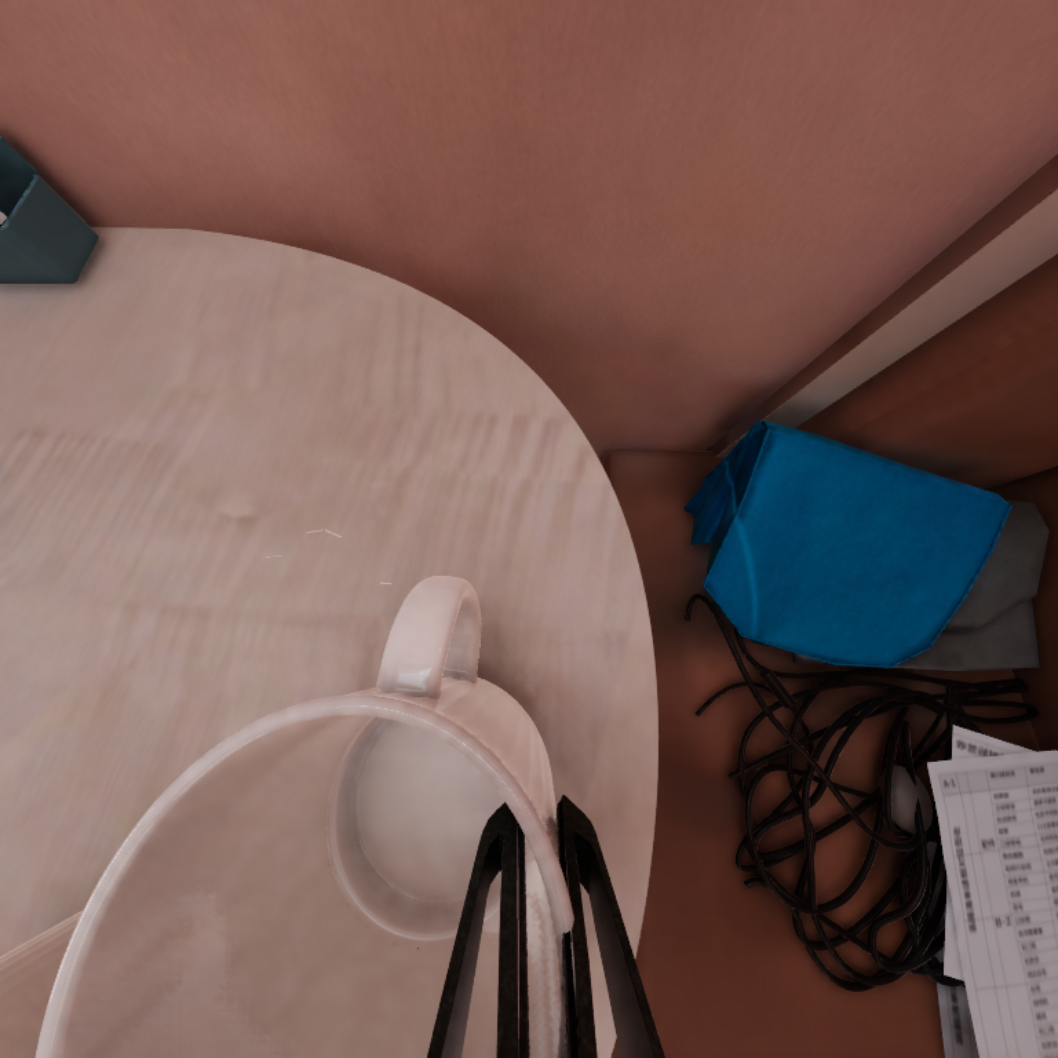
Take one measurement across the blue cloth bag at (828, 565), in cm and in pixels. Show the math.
Physical span ≈ 23.9 cm
Edge pixels: (799, 654), (866, 451)
Span in pixels = √((866 - 799)² + (654 - 451)²) = 214 px
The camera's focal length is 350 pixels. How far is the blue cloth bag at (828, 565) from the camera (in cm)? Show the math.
Depth = focal length · physical span / span in pixels = 350 · 23.9 / 214 = 39.1 cm
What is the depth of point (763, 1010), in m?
0.348
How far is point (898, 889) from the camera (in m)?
0.369
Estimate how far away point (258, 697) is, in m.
0.172
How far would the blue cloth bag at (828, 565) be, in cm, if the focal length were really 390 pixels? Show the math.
Depth = focal length · physical span / span in pixels = 390 · 23.9 / 214 = 43.6 cm
